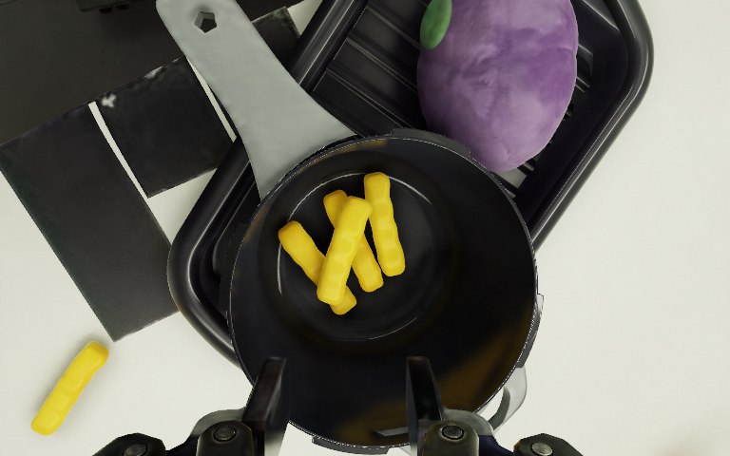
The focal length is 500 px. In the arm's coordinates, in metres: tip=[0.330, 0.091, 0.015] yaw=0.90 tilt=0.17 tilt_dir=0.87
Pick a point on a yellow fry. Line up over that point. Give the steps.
Yellow fry: at (379, 182)
Where the gripper would land: (324, 296)
Gap right in the picture ~ 0.029 m
Gap up in the picture ~ 0.051 m
Picture right, in the arm's axes = (cos(yaw), sin(yaw)) = (cos(0.90), sin(0.90)) = (0.622, 0.783)
Picture up, in the arm's axes = (-sin(yaw), cos(yaw)) = (-0.783, 0.622)
Move = gap right * picture right + gap up * picture up = 0.029 * (0.622, 0.783) + 0.051 * (-0.783, 0.622) = (-0.022, 0.054) m
Goal = tip + move = (0.330, 0.091) + (-0.022, 0.054) = (0.308, 0.145) m
Length of the move = sqrt((-0.022)**2 + 0.054**2) = 0.058 m
Lined up before the move (within 0.02 m)? 0.058 >= 0.02, so no
